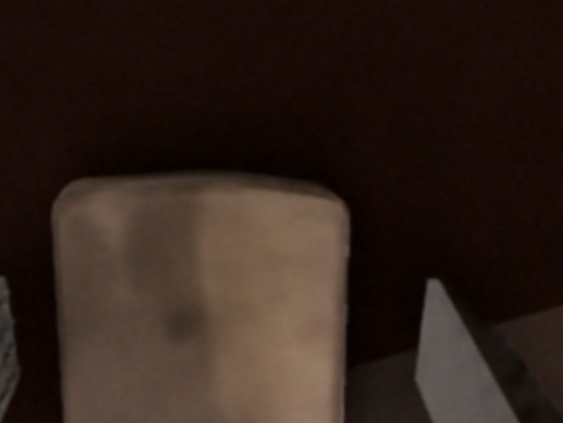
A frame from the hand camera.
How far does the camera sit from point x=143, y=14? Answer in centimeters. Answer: 13.4
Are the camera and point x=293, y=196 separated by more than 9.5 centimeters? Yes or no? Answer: yes
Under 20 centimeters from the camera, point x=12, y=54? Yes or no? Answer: yes
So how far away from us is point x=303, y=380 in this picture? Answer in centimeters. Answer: 13.7
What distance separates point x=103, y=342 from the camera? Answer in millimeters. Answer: 132
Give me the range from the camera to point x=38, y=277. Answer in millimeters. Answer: 143
